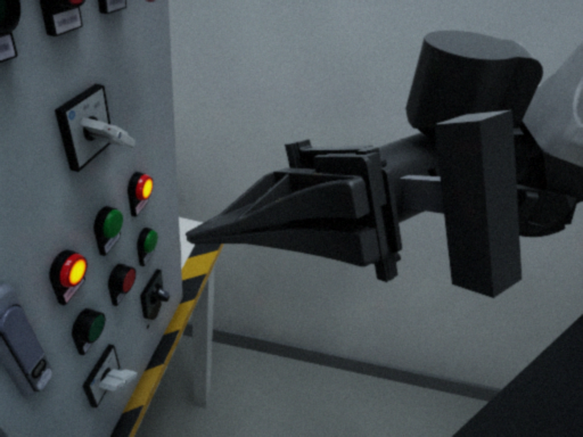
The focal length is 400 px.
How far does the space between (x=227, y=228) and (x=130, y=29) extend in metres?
0.207

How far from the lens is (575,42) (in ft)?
2.270

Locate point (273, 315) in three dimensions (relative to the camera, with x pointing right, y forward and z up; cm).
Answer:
(-5.9, 132.8, -32.7)

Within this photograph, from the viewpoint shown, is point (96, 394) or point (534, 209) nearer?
point (534, 209)

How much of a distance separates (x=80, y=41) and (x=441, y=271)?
3.348ft

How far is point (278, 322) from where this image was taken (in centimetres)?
134.9

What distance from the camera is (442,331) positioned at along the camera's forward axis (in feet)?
4.106

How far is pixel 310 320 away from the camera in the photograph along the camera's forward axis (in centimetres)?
131.5

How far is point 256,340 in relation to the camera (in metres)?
1.418

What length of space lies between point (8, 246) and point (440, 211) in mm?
273

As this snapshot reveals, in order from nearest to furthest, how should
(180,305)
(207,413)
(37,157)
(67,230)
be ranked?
(37,157)
(67,230)
(180,305)
(207,413)

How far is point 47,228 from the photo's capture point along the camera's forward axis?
290mm

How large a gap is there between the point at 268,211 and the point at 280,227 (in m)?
0.015

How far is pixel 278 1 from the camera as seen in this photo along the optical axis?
2.360 feet

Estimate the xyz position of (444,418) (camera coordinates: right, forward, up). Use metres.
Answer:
(0.534, 1.378, -0.696)

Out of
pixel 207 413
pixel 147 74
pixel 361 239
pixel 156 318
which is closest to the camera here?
pixel 361 239

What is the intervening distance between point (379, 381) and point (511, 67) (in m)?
1.404

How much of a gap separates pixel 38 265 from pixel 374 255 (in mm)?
242

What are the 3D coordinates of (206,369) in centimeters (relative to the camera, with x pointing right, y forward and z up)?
(-23.9, 111.4, -42.5)

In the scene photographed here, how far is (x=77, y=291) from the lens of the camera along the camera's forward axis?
0.352 m

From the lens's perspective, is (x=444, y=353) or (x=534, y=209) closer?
(x=534, y=209)

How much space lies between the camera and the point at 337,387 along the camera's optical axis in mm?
1403

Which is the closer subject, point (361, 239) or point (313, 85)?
point (361, 239)
